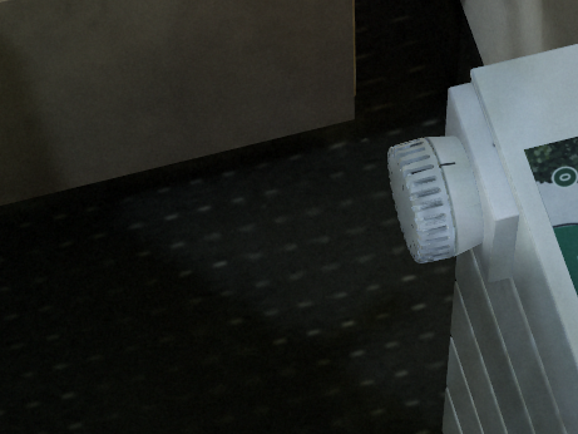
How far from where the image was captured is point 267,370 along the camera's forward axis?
1654mm

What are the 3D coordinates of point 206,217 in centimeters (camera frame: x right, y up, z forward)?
(-6.4, 0.0, 171.8)

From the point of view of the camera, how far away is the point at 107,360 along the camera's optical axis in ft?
5.458

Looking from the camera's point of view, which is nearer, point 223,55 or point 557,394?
point 557,394

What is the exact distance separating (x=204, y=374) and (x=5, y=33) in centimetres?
33.5

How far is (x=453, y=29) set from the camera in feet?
5.643

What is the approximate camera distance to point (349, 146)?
174.4 cm

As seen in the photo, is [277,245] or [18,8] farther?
[277,245]

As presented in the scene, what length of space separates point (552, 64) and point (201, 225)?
0.675 meters

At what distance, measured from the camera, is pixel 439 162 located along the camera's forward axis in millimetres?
1063

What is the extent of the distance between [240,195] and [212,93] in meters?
0.160

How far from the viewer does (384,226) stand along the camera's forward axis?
67.26 inches

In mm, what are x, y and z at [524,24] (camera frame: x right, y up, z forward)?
(157, 129, 1483)

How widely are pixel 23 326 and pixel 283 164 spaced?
0.788 feet

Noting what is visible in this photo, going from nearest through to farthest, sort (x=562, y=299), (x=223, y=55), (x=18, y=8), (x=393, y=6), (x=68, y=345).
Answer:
(x=562, y=299) < (x=18, y=8) < (x=223, y=55) < (x=68, y=345) < (x=393, y=6)

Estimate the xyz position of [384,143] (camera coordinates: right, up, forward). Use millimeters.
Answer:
(75, 58, 1744)

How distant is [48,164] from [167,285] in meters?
0.146

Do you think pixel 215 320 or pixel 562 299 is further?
pixel 215 320

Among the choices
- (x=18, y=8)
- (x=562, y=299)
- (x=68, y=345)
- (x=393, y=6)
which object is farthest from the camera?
(x=393, y=6)

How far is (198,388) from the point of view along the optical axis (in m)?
1.650

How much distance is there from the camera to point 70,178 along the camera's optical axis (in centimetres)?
163.6

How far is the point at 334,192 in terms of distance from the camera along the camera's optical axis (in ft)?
5.658

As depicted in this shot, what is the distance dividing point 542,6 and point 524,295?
0.390m
